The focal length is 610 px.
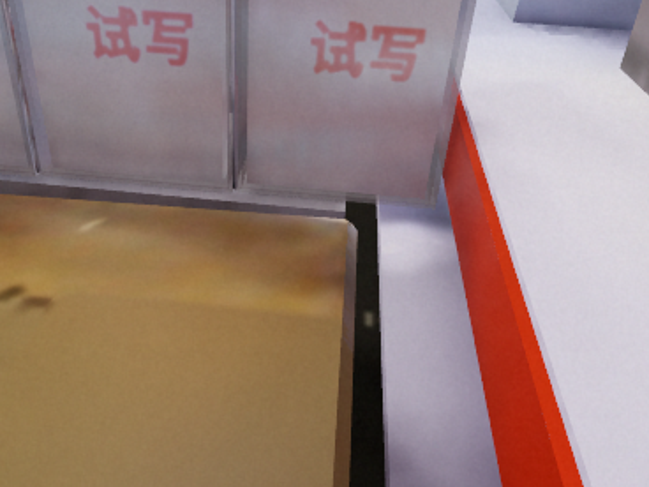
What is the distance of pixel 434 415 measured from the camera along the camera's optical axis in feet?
1.570

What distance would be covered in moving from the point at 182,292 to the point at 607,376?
0.132 metres

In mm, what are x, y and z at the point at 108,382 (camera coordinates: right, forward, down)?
(-63, 176, 40)

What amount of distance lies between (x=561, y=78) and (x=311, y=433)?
0.231 m

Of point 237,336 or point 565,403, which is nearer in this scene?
point 565,403

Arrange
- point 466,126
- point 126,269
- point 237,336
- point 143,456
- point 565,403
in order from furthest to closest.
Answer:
point 466,126, point 126,269, point 237,336, point 143,456, point 565,403

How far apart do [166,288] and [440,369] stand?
0.351 m

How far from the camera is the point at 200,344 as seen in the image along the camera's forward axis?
19.1 cm

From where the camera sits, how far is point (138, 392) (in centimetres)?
17.4

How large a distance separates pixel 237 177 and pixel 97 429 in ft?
0.461

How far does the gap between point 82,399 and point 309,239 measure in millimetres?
105

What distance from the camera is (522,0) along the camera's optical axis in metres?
0.382

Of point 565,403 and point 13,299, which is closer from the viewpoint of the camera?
point 565,403

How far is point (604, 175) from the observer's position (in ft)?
0.739

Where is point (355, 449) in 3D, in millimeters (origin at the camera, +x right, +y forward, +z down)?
(52, 1125, 366)

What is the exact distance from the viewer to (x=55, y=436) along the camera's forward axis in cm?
16.0

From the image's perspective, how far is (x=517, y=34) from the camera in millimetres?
371

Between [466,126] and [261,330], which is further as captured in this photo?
[466,126]

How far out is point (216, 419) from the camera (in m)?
0.170

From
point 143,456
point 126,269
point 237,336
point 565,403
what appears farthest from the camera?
point 126,269

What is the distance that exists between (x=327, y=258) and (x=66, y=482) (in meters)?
0.117

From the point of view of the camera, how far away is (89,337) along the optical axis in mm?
189

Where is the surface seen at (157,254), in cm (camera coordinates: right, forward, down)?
(-6.3, 22.6, 0.4)
